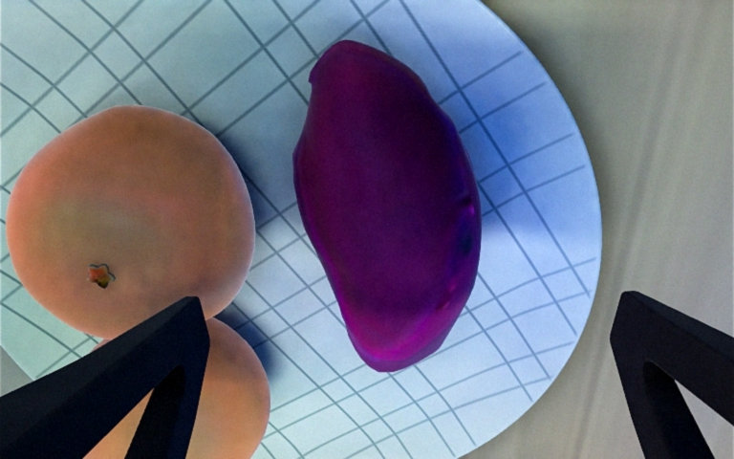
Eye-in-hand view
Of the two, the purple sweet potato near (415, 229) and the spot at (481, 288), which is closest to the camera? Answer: the purple sweet potato near (415, 229)
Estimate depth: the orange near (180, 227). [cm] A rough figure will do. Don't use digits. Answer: fifteen centimetres
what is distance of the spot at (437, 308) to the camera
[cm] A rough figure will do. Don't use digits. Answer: sixteen centimetres
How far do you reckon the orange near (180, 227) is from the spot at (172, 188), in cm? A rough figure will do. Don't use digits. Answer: one centimetre
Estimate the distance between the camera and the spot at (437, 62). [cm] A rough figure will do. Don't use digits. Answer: seventeen centimetres
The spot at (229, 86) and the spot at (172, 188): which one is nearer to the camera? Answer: the spot at (172, 188)
